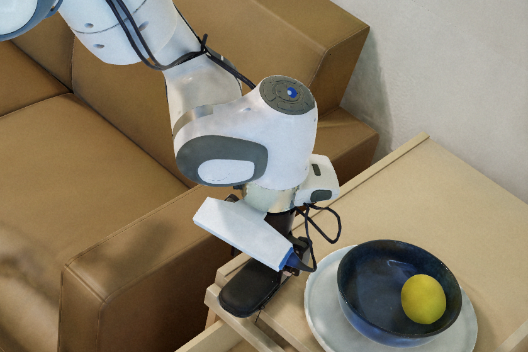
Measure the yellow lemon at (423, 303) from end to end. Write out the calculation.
Real size ≈ 7.4 cm
Edge pixels: (423, 274), (423, 323)
Size in the image = 323 − 274 = 49 px
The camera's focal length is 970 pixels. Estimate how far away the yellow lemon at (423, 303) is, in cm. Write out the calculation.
Distance = focal length × real size / size in the image = 970 × 7.4 / 49 = 146.5 cm
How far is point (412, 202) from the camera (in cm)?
166.4
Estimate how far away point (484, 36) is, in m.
1.644
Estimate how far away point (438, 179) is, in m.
1.715
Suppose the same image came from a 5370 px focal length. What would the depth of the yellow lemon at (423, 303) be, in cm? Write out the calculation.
Distance = focal length × real size / size in the image = 5370 × 7.4 / 49 = 811.0 cm
